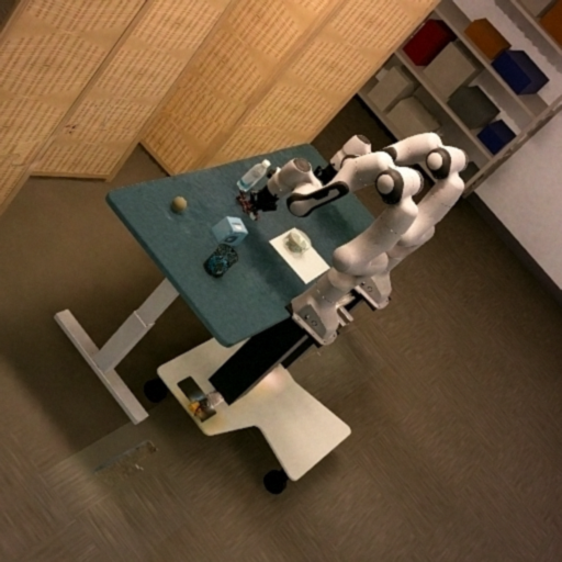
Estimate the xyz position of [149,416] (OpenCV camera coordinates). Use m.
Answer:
(-0.536, 0.554, 3.847)

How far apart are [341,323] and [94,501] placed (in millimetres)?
1186

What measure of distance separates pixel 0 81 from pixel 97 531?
1.586 metres

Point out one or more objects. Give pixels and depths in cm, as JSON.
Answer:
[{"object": "white paper", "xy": [311, 261], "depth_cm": 389.5}, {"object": "clear water bottle", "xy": [248, 178], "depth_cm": 386.0}, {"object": "black mesh cup", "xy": [206, 269], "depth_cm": 341.9}, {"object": "light blue box", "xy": [232, 227], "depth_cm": 354.2}]

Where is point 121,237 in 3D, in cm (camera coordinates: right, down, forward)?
(-75.4, -20.5, 444.5)

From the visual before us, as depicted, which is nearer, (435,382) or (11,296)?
(11,296)

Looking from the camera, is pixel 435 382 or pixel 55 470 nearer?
pixel 55 470

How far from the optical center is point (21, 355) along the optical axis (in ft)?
11.913

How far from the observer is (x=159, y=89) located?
422.1 cm

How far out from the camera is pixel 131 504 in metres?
3.513

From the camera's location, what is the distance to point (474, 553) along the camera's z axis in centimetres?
461.7

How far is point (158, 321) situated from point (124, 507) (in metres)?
1.004

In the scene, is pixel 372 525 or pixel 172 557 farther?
pixel 372 525

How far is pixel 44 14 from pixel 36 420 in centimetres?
146.5

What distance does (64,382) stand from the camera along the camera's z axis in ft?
12.068

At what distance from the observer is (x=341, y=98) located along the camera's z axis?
4.844 metres

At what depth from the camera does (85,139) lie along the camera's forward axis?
168.03 inches

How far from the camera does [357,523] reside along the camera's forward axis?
4226 mm
